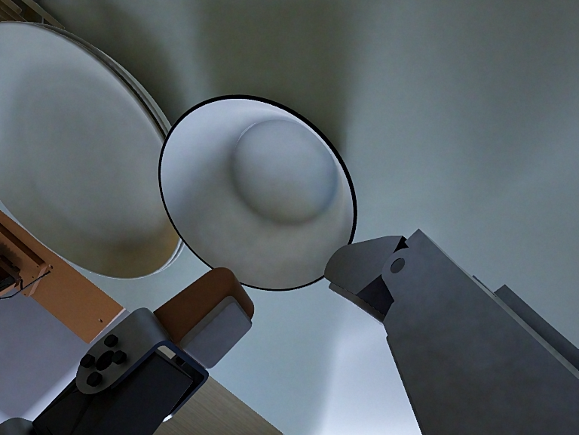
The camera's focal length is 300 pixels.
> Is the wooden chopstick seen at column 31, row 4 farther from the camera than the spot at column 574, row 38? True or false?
true
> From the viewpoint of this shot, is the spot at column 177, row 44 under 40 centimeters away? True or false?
true
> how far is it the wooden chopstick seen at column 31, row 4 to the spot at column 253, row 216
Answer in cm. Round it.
Straight-line distance, the wooden chopstick seen at column 31, row 4 to the spot at column 253, row 216: 20 centimeters.
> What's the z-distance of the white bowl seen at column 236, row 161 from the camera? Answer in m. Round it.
Measured from the camera, the white bowl seen at column 236, row 161 is 0.21 meters away.
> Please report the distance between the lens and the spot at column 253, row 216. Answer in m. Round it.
The estimated depth of the spot at column 253, row 216 from the camera is 0.22 meters.
